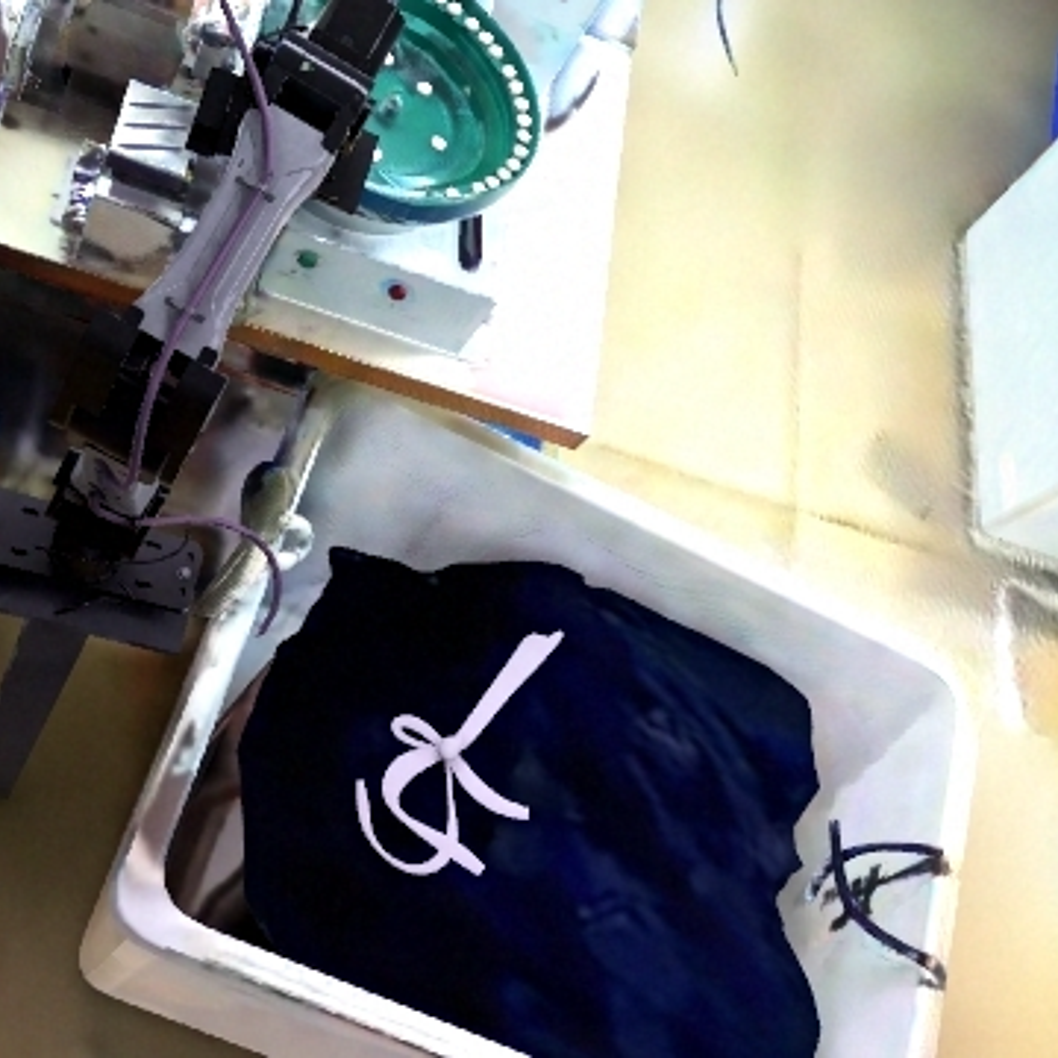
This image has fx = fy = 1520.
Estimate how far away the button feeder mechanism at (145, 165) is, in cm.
150.3
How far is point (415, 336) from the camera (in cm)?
162.4
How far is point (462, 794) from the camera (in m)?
1.76
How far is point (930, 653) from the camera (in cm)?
192.6
